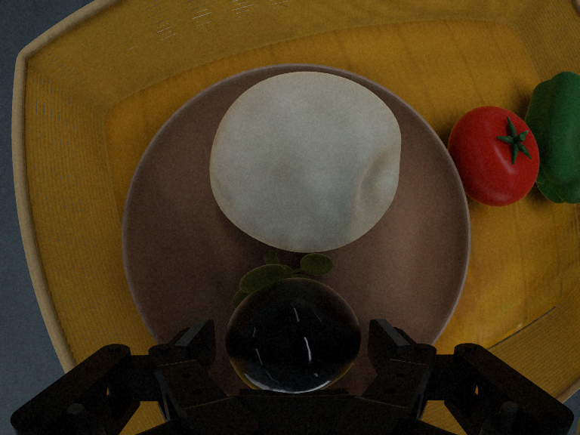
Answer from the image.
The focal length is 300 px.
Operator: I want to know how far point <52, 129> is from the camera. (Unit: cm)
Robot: 14.0 centimeters
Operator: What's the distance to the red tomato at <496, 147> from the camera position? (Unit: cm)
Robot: 12.6 centimeters
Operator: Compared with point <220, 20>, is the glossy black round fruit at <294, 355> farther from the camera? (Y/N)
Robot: N
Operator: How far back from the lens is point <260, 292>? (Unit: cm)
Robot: 12.5 centimeters
